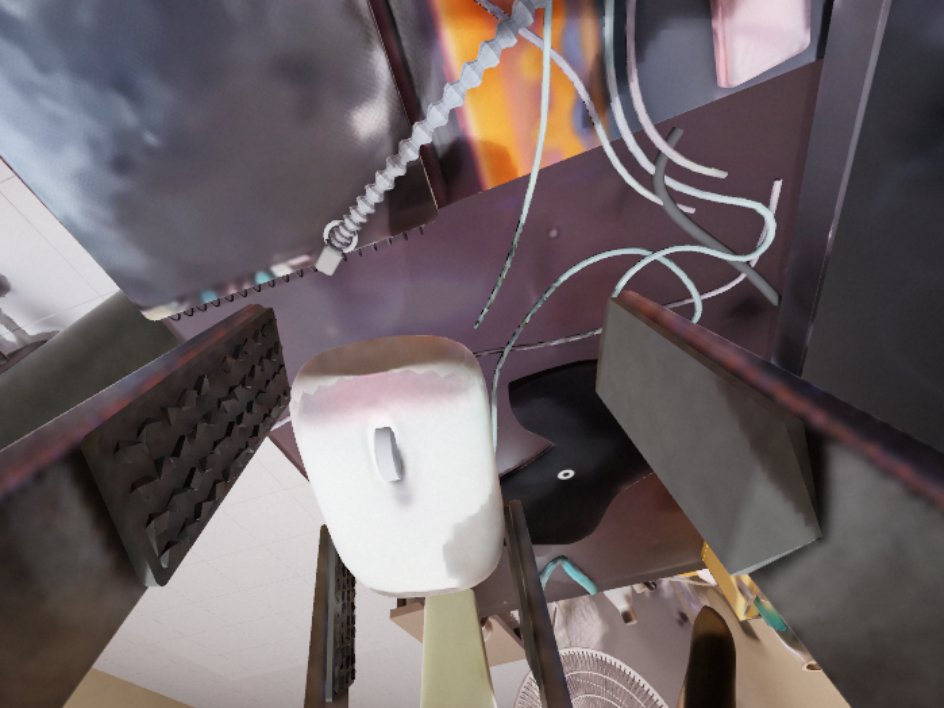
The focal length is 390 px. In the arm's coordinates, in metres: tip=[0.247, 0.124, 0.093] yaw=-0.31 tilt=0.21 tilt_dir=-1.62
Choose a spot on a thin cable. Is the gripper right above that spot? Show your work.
Thin cable: at (558, 58)
Where the gripper would land: (425, 209)
Gap right in the picture ≈ 0.062 m
Gap up in the picture ≈ 0.060 m
Picture right, in the arm's axes = (cos(yaw), sin(yaw)) = (cos(-0.31), sin(-0.31)) = (0.952, -0.305)
Picture up, in the arm's axes = (-sin(yaw), cos(yaw)) = (0.305, 0.952)
Move = gap right × picture right + gap up × picture up = 0.062 × (0.952, -0.305) + 0.060 × (0.305, 0.952) = (0.077, 0.038) m
New position = tip + move = (0.247, 0.124) + (0.077, 0.038) = (0.324, 0.162) m
Length of the move = √(0.077² + 0.038²) = 0.086 m
Lined up (within 0.02 m)? 0.086 ≥ 0.02, so no
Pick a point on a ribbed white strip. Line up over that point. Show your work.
Ribbed white strip: at (474, 68)
Where the gripper would land: (425, 209)
Gap right in the picture ≈ 0.022 m
Gap up in the picture ≈ 0.058 m
Picture right, in the arm's axes = (cos(yaw), sin(yaw)) = (cos(-0.31), sin(-0.31)) = (0.952, -0.305)
Picture up, in the arm's axes = (-sin(yaw), cos(yaw)) = (0.305, 0.952)
Move = gap right × picture right + gap up × picture up = 0.022 × (0.952, -0.305) + 0.058 × (0.305, 0.952) = (0.039, 0.049) m
New position = tip + move = (0.247, 0.124) + (0.039, 0.049) = (0.286, 0.173) m
Length of the move = √(0.039² + 0.049²) = 0.063 m
Lined up before the move (within 0.02 m)? 0.063 ≥ 0.02, so no
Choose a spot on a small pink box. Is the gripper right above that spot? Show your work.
Small pink box: at (777, 19)
Where the gripper would land: (425, 209)
Gap right in the picture ≈ 0.151 m
Gap up in the picture ≈ 0.069 m
Picture right, in the arm's axes = (cos(yaw), sin(yaw)) = (cos(-0.31), sin(-0.31)) = (0.952, -0.305)
Picture up, in the arm's axes = (-sin(yaw), cos(yaw)) = (0.305, 0.952)
Move = gap right × picture right + gap up × picture up = 0.151 × (0.952, -0.305) + 0.069 × (0.305, 0.952) = (0.165, 0.020) m
New position = tip + move = (0.247, 0.124) + (0.165, 0.020) = (0.412, 0.144) m
Length of the move = √(0.165² + 0.020²) = 0.166 m
Lined up (within 0.02 m)? 0.166 ≥ 0.02, so no
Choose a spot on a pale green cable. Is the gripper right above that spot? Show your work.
Pale green cable: at (677, 268)
Where the gripper would land: (425, 209)
Gap right in the picture ≈ 0.145 m
Gap up in the picture ≈ -0.043 m
Picture right, in the arm's axes = (cos(yaw), sin(yaw)) = (cos(-0.31), sin(-0.31)) = (0.952, -0.305)
Picture up, in the arm's axes = (-sin(yaw), cos(yaw)) = (0.305, 0.952)
Move = gap right × picture right + gap up × picture up = 0.145 × (0.952, -0.305) + (-0.043) × (0.305, 0.952) = (0.125, -0.085) m
New position = tip + move = (0.247, 0.124) + (0.125, -0.085) = (0.372, 0.039) m
Length of the move = √(0.125² + (-0.085)²) = 0.151 m
Lined up (within 0.02 m)? 0.151 ≥ 0.02, so no
